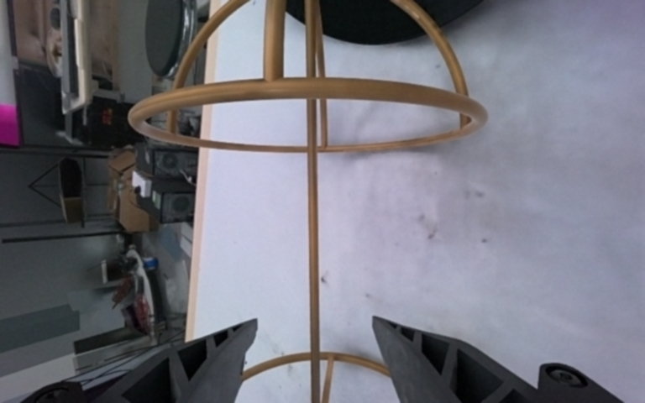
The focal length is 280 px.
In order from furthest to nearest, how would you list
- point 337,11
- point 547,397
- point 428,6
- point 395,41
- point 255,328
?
point 337,11 > point 395,41 > point 428,6 > point 255,328 > point 547,397

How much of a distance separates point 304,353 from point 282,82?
23.2 cm

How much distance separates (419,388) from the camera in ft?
0.227

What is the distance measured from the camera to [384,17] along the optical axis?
0.203 metres

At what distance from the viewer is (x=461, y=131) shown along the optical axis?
14.6 cm

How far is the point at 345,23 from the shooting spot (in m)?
0.228

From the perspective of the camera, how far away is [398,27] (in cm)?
19.6

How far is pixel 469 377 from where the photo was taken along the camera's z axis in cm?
7.1

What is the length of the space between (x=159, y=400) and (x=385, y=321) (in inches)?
2.81

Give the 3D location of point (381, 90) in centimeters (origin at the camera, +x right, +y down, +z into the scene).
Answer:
(1.6, -2.9, 7.5)

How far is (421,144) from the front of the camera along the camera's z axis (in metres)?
0.188

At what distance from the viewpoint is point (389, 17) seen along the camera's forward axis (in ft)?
0.657

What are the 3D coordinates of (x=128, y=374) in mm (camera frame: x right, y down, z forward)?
(-43, 39, 64)

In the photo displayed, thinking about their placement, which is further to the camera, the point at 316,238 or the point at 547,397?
the point at 316,238

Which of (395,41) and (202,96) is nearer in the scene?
(202,96)

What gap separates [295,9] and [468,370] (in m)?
0.279

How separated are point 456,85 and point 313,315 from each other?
0.468 feet

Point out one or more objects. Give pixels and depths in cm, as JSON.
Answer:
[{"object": "gold wire hat stand", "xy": [278, 86], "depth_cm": 7.2}]
